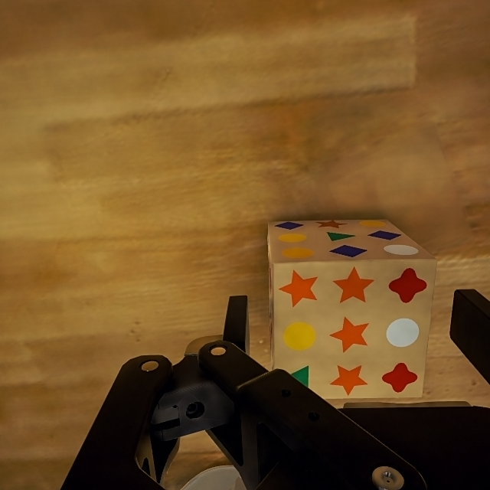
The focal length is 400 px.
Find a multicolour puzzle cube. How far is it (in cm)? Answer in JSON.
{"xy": [377, 325], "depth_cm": 14.3}
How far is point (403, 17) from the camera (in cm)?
16.3
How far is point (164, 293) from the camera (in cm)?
20.5
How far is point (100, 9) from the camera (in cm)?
16.6
